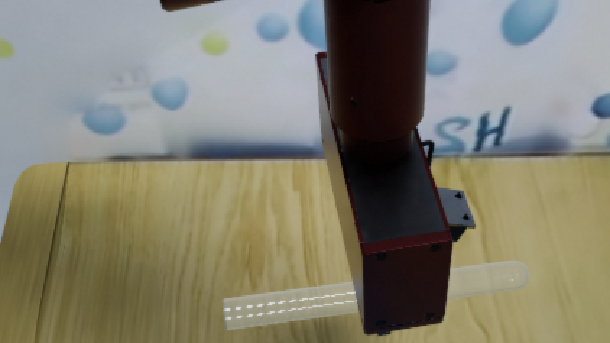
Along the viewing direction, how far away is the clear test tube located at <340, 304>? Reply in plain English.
Maybe 0.533 metres.

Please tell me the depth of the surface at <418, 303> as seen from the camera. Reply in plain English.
0.424 metres from the camera.

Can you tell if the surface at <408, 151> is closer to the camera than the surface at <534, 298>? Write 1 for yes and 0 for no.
1

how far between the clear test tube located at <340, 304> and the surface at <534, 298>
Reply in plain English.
~0.243 metres

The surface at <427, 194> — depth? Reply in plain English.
0.406 metres, roughly.

